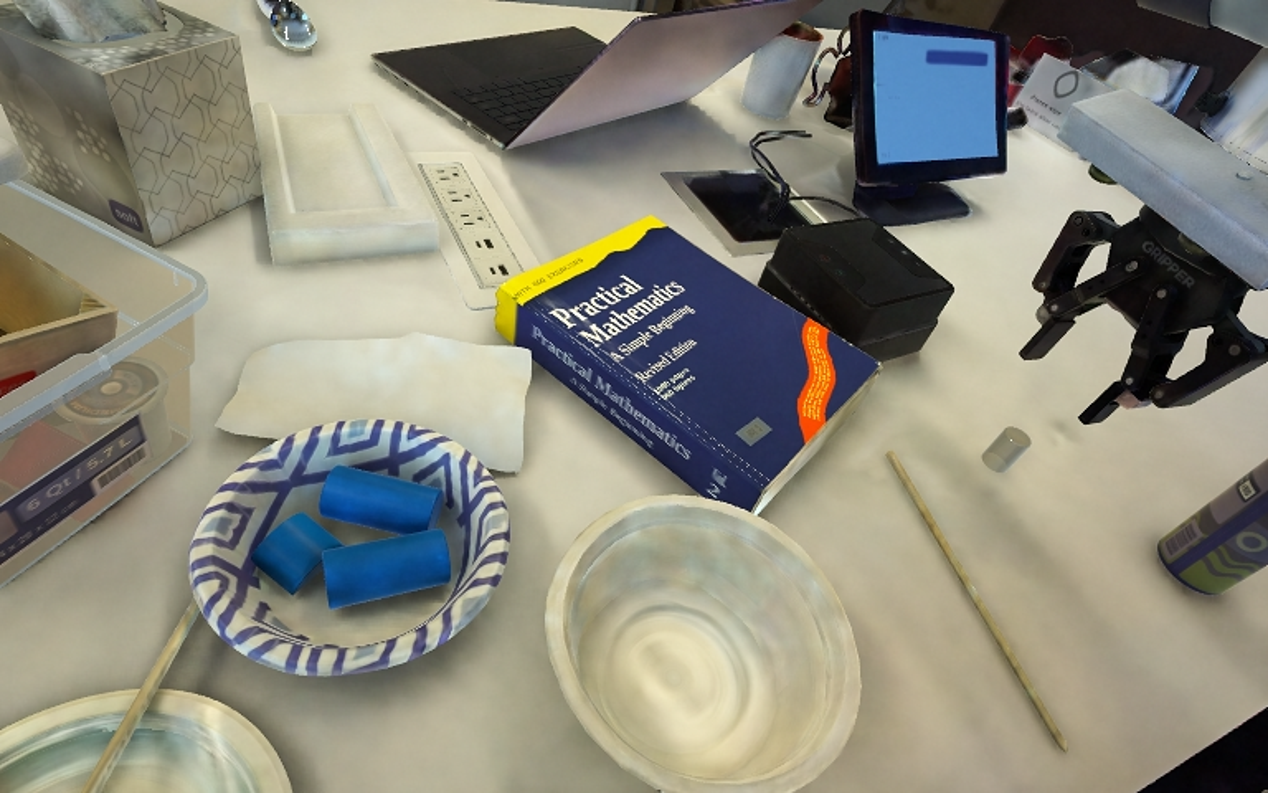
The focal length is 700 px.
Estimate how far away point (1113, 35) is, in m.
1.31
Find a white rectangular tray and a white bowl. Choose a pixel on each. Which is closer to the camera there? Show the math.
White rectangular tray: pixel (329, 185), depth ≈ 59.4 cm
White bowl: pixel (737, 660), depth ≈ 38.4 cm
Depths: 38.4 < 59.4
Closer to the camera: white bowl
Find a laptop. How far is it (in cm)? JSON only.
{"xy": [586, 80], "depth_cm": 63.8}
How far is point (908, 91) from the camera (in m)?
0.78
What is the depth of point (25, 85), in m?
0.46
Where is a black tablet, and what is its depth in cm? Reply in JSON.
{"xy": [935, 109], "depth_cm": 80.3}
